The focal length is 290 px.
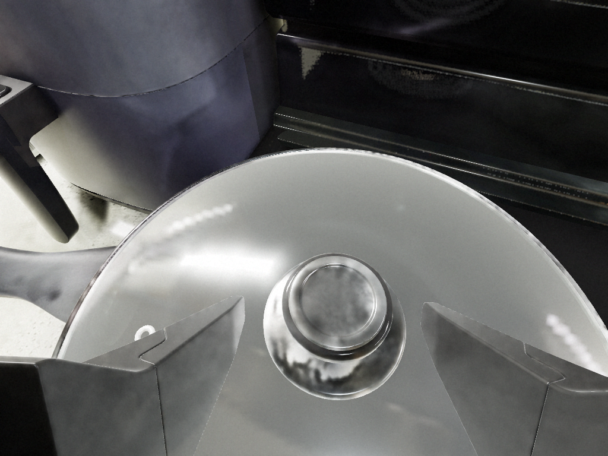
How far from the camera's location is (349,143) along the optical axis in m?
0.32

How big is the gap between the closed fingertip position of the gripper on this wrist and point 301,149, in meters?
0.14

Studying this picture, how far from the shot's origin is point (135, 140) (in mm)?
235

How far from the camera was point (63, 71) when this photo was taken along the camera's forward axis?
193 mm

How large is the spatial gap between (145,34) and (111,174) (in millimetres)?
147

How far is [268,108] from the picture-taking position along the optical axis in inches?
13.04

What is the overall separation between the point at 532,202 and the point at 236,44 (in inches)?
12.17

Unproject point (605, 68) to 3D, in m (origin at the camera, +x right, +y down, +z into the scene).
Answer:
(0.216, -0.114, 0.205)

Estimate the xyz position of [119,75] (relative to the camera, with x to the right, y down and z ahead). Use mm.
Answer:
(-125, -103, 195)

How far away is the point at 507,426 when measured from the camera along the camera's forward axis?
0.06 metres

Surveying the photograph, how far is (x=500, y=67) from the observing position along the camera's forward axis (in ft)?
0.80

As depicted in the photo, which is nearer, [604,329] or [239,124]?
[604,329]

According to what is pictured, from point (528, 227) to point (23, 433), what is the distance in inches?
13.48

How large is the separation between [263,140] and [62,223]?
20.9cm

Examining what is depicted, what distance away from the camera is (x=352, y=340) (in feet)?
0.31

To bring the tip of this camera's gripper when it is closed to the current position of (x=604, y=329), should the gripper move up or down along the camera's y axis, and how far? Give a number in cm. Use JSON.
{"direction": "down", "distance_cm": 1.8}

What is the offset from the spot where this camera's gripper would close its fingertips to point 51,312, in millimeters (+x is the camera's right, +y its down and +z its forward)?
(-152, 15, 52)

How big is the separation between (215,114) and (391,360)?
234mm

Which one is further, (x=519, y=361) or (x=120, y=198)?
(x=120, y=198)

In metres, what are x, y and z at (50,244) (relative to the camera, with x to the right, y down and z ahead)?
(-0.281, 0.018, 0.318)

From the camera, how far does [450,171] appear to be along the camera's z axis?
299mm

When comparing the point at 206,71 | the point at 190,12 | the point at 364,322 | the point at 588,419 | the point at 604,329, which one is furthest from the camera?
the point at 206,71

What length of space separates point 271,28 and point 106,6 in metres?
0.16

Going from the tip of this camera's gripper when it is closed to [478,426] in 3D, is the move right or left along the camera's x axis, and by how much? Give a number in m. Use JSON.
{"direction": "right", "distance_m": 0.034}

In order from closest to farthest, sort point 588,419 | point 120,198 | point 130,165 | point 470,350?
point 588,419 → point 470,350 → point 130,165 → point 120,198

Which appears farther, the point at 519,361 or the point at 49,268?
the point at 49,268

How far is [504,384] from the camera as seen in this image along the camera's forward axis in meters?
0.07
